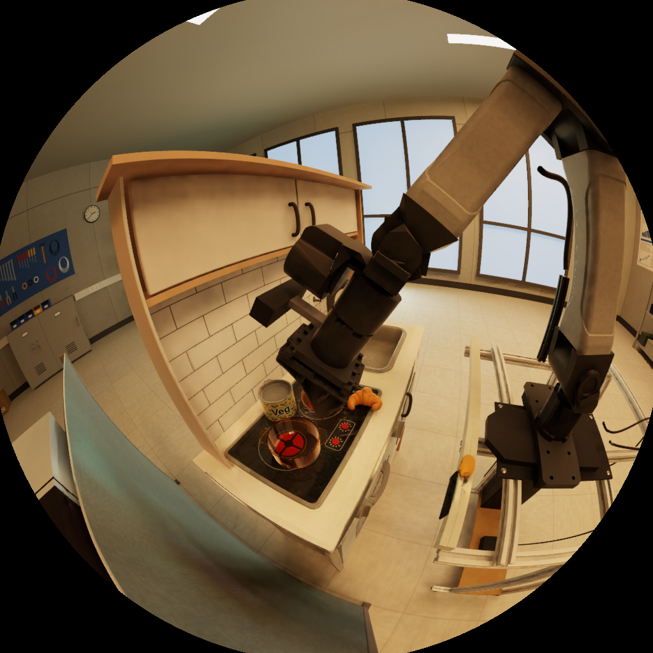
Can you tell if the bread seen at (364, 394) is closer to the camera than the clear cooking pot seen at (286, 447)? Write 1 for yes and 0 for no.
Answer:
0
Looking at this photo, is the point at (518, 410) or the point at (490, 511) farther from where the picture was taken?
Answer:
point at (490, 511)
Which of the point at (444, 370) and the point at (205, 278) is at the greater distance from the camera?
Answer:
point at (444, 370)
